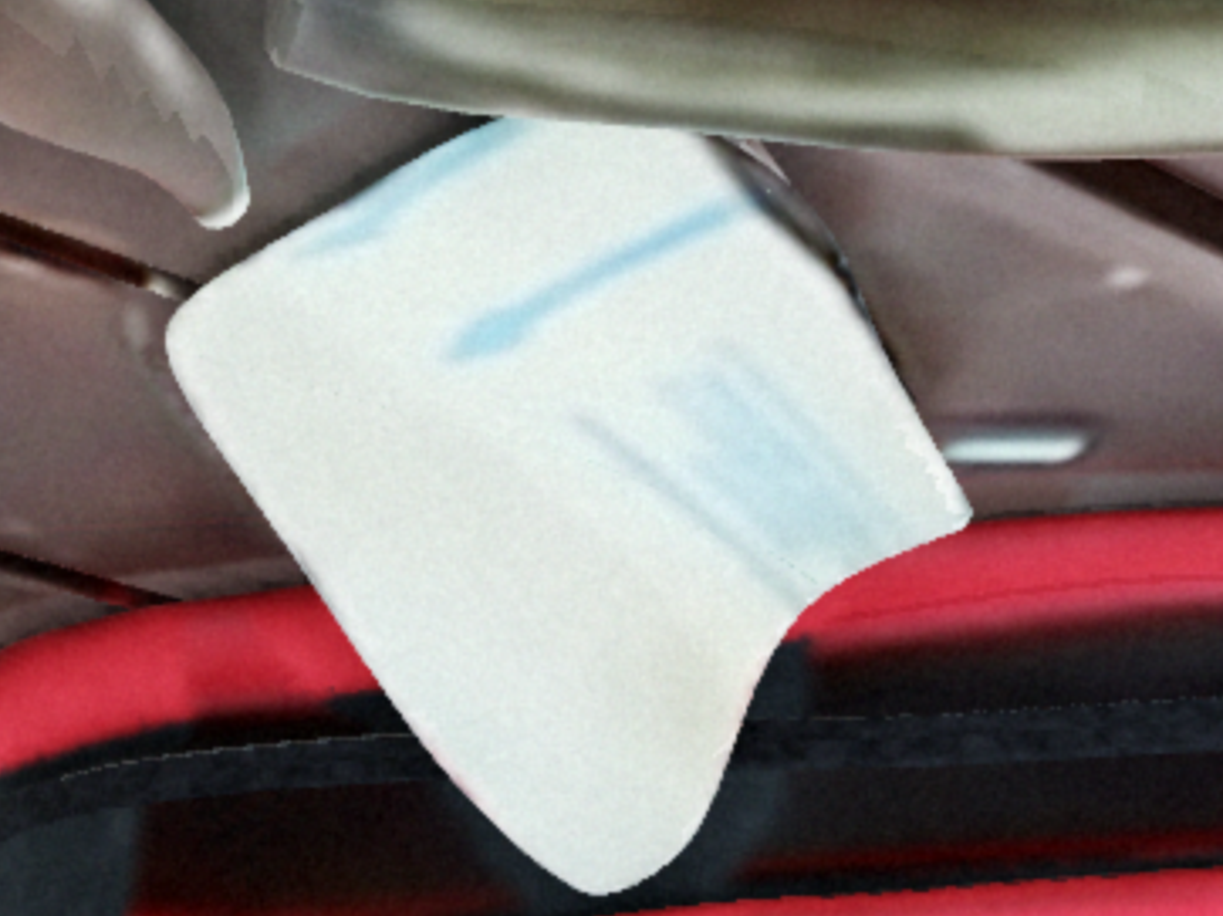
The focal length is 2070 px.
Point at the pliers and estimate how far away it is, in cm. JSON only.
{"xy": [457, 5], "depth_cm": 17.6}
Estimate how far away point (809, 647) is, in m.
0.275
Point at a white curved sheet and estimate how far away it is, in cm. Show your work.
Position in the image: (501, 464)
Edge pixels: (348, 635), (858, 285)
Apparent size = √((858 - 348)² + (635 - 285)²) = 619 px
Physical size ≈ 7.2 cm
Depth = focal length · physical size / apparent size = 2070 · 7.2 / 619 = 24.1 cm
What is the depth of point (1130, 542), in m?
0.270
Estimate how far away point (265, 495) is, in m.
0.243
